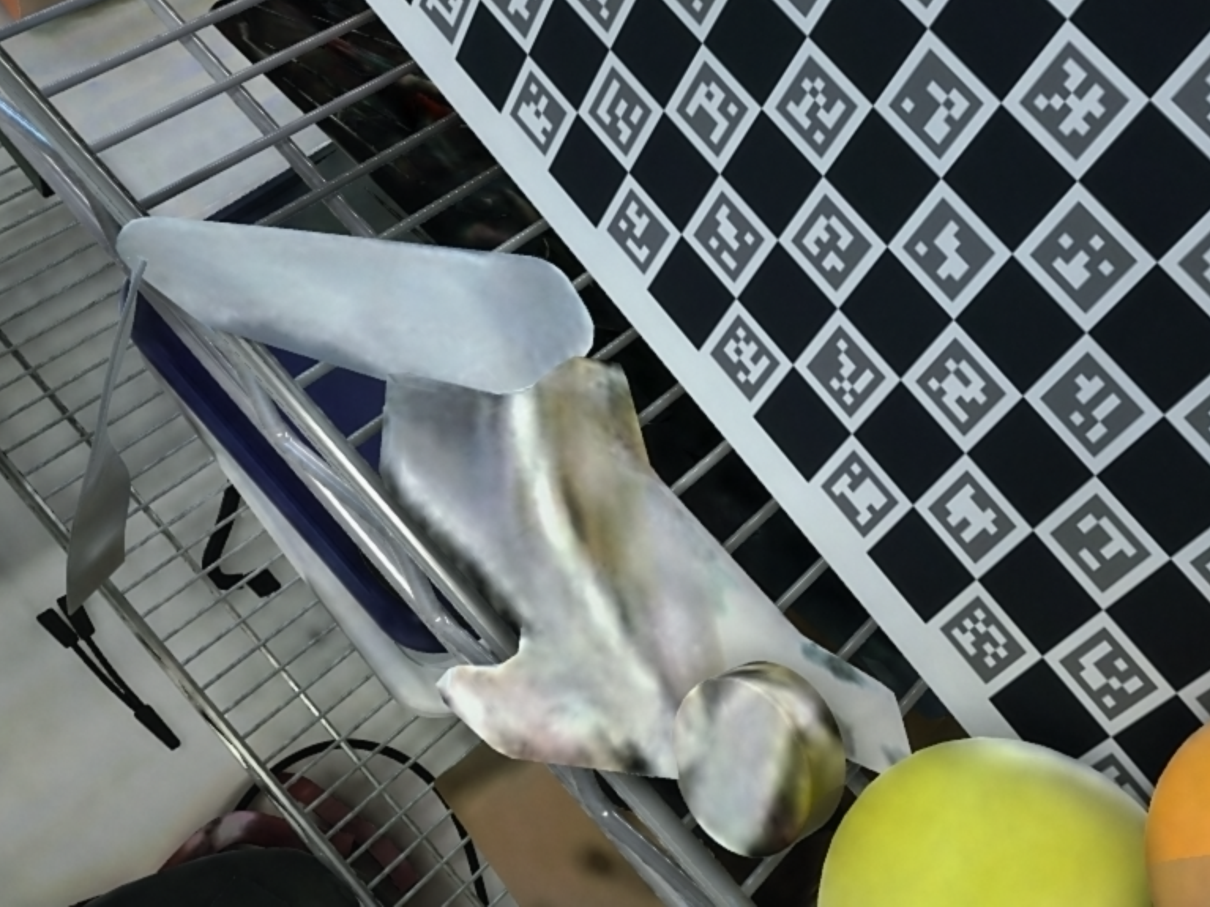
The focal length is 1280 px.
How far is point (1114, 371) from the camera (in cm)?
23.6
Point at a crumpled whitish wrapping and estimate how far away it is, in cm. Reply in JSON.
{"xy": [584, 499], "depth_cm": 30.6}
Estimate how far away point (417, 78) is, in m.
0.495
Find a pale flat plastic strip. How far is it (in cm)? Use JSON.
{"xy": [343, 287], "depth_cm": 31.8}
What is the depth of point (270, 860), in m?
0.789
